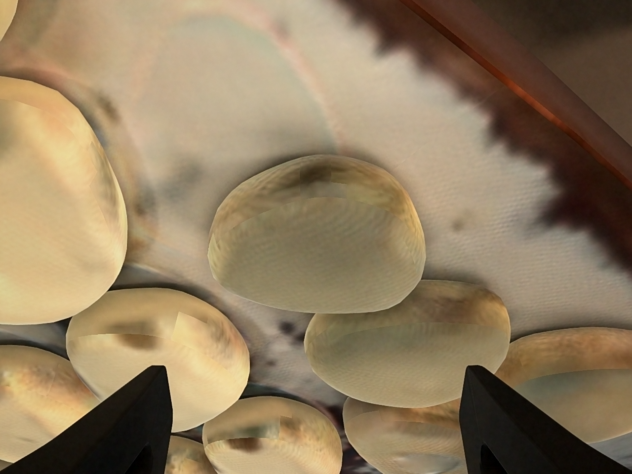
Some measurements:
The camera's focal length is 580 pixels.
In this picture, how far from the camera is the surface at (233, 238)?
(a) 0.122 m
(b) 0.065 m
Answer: a
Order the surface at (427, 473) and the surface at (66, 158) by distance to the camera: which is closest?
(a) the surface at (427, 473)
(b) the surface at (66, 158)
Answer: b
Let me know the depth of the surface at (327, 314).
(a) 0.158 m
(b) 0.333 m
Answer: a
